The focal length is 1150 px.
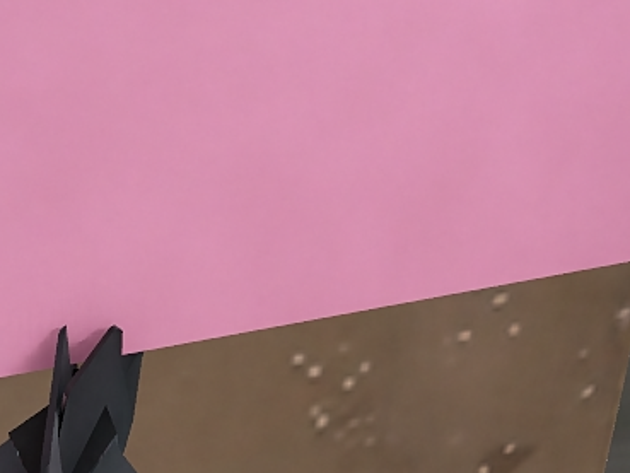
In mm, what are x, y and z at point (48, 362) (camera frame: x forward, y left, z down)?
(90, 21, 10)

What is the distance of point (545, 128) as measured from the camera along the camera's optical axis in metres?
0.100

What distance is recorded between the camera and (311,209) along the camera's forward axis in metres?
0.094

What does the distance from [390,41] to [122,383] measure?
0.035 metres

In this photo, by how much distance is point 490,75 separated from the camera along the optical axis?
0.314 ft

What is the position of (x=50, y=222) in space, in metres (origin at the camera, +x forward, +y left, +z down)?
(0.085, 0.020, -0.001)

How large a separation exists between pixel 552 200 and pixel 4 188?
1.89 inches

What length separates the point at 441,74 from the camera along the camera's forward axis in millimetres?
94

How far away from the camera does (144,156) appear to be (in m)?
0.086

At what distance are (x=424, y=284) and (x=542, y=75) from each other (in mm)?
20

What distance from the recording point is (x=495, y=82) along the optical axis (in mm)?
96

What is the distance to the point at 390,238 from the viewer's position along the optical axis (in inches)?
3.86

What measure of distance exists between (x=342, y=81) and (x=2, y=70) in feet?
0.086

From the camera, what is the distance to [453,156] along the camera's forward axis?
0.319 ft

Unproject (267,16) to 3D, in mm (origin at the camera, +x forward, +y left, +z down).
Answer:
(86, 4, -16)

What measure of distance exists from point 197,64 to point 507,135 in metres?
0.029

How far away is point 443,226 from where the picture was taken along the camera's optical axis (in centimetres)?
10.0

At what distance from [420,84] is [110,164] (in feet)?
0.085
